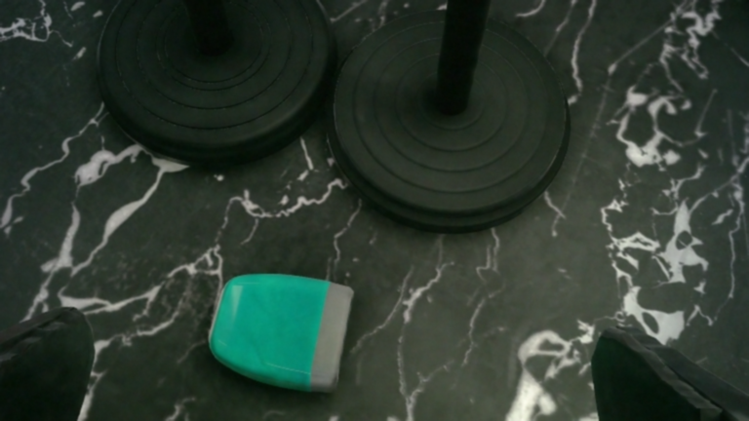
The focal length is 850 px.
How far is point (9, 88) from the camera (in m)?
0.41
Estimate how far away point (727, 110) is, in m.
0.41
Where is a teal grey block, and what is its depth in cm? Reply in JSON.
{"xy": [306, 355], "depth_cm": 33.5}
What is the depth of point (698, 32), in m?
0.43
